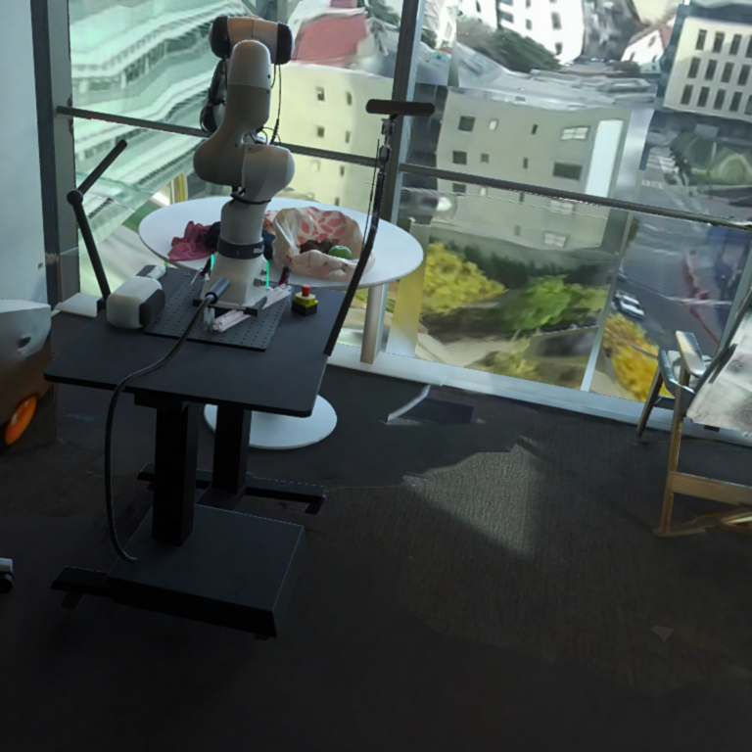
### What is the width of the white rounded box located at (136, 297) (metres)?
0.15 m

### Next: the pink cloth located at (186, 250) or the white rounded box located at (136, 297), which is closer to the camera?
The white rounded box

